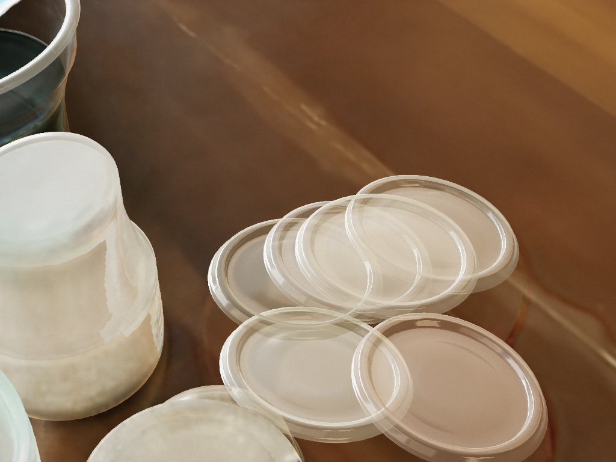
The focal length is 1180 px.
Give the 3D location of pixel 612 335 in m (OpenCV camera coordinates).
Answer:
(0.115, 0.040, 0.448)

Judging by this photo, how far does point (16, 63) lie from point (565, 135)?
238mm

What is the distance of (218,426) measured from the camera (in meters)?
0.391

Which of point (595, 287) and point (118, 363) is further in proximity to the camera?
point (595, 287)

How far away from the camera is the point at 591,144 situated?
20.48 inches

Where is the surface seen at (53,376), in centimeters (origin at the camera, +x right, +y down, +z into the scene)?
(-8.6, 4.9, 39.9)

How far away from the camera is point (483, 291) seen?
463mm

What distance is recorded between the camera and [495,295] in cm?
46.2

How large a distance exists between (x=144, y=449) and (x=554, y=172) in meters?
0.223

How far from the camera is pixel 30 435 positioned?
1.010 ft

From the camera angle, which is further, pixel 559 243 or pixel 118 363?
pixel 559 243

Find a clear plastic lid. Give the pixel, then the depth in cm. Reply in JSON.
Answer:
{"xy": [361, 245], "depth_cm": 45.6}

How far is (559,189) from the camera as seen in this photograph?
1.646 ft

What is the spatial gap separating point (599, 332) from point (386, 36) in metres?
0.194

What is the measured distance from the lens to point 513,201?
1.629 ft

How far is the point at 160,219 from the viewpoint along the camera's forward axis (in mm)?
489

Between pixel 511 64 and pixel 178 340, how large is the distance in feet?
0.716
